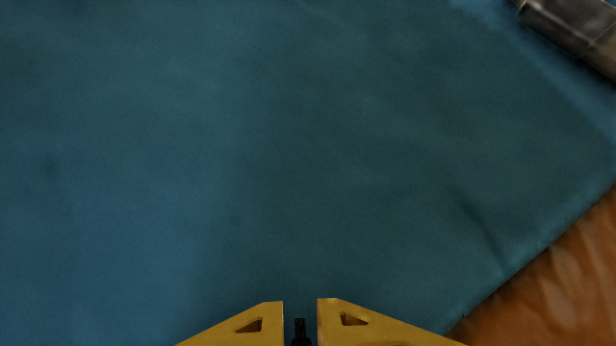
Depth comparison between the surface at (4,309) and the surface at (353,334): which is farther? The surface at (4,309)
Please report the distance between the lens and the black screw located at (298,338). 9.2 cm
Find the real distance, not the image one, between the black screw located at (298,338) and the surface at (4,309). 7.6 cm
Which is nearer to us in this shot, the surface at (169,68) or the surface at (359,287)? The surface at (359,287)
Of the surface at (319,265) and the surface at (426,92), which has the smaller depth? The surface at (319,265)
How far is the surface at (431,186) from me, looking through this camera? 12.9 cm
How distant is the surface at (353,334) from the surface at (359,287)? 4.1 cm
